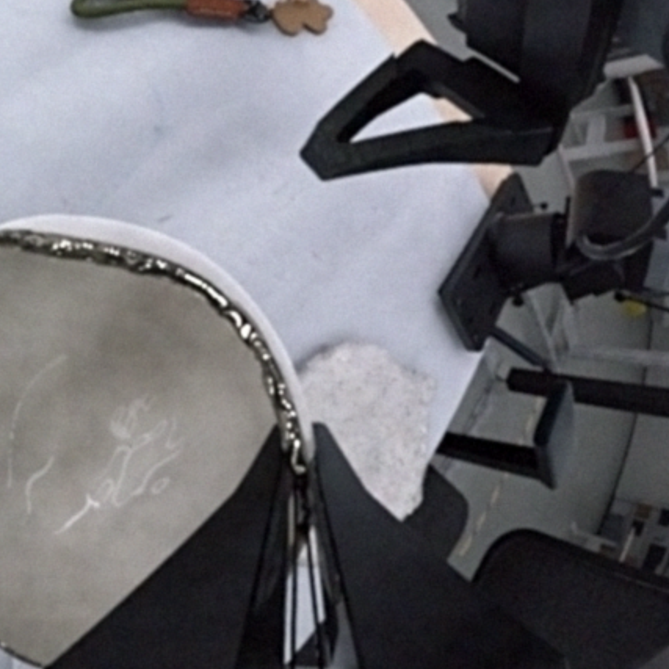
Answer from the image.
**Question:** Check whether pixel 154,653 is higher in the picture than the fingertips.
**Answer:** No.

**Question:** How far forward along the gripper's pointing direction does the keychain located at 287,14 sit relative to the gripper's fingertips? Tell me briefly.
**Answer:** The keychain located at 287,14 is 19.5cm ahead.

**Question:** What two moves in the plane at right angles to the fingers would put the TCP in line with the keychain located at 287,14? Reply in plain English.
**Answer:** 0.2cm left and 16.3cm up to line up with the keychain located at 287,14.

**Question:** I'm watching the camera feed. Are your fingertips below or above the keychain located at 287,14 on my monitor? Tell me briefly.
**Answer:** The fingertips appear below the keychain located at 287,14 in the photo.

